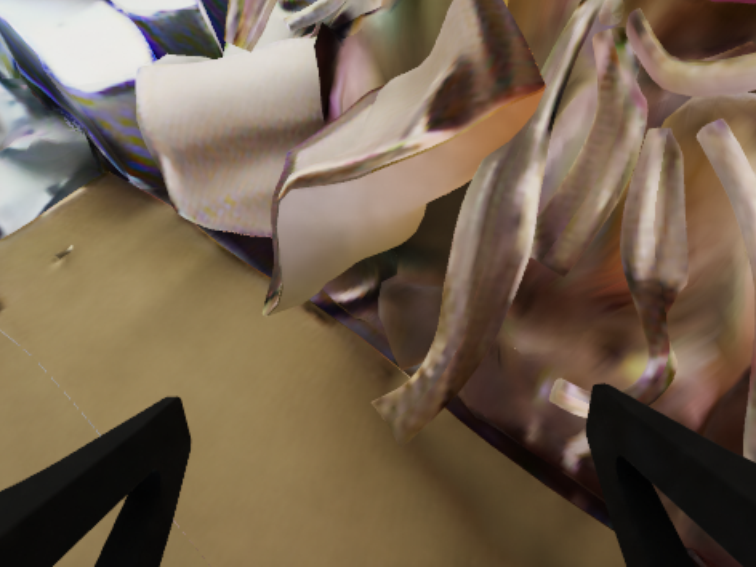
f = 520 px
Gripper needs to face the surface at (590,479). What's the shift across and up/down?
8.1 centimeters to the right and 9.0 centimeters down in the gripper's own frame.
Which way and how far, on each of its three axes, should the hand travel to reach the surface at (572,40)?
Move the gripper 4.9 centimeters to the right, 7.2 centimeters up and 5.9 centimeters forward.
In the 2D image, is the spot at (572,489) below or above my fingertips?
In the 2D image, the spot at (572,489) is below the fingertips.
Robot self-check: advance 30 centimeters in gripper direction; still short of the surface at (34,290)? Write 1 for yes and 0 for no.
0
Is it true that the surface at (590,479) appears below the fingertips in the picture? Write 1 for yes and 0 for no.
1.
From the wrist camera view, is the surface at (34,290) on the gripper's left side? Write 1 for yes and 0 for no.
1
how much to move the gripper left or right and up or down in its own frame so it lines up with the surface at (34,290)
The alignment correction needed for the surface at (34,290) in the gripper frame is 19.1 centimeters to the left and 5.9 centimeters down.
